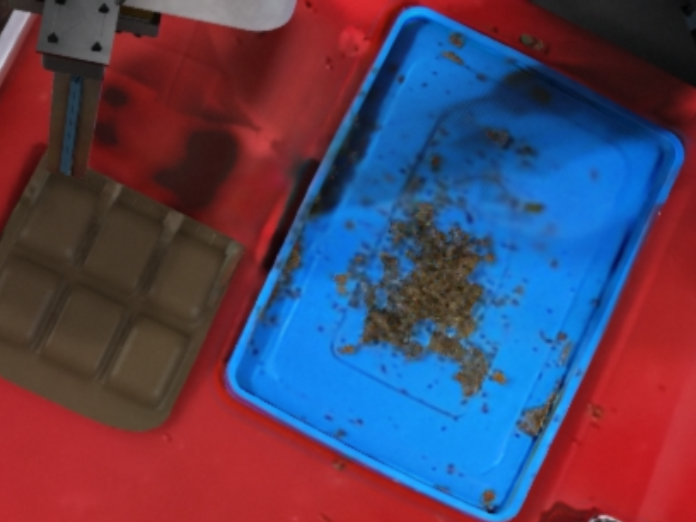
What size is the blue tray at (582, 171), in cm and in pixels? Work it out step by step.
Physical size ≈ 23.1 cm
Edges: (359, 463), (549, 67)
Apparent size = √((549 − 359)² + (463 − 67)²) = 439 px
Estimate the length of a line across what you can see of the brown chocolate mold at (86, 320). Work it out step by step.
Physical size ≈ 11.2 cm
Edges: (48, 400), (146, 196)
Apparent size = √((146 − 48)² + (400 − 196)²) = 226 px
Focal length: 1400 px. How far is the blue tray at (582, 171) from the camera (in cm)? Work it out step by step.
Depth = focal length × physical size ÷ apparent size = 1400 × 23.1 ÷ 439 = 73.7 cm
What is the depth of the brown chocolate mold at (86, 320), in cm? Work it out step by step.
Depth = focal length × physical size ÷ apparent size = 1400 × 11.2 ÷ 226 = 69.4 cm
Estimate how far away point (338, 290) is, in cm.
70.2
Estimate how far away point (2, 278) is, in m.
0.680
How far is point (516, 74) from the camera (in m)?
0.733
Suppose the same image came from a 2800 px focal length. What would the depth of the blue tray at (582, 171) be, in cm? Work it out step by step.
Depth = focal length × physical size ÷ apparent size = 2800 × 23.1 ÷ 439 = 147.3 cm
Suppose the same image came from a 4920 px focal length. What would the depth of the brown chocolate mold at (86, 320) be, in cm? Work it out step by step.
Depth = focal length × physical size ÷ apparent size = 4920 × 11.2 ÷ 226 = 243.8 cm
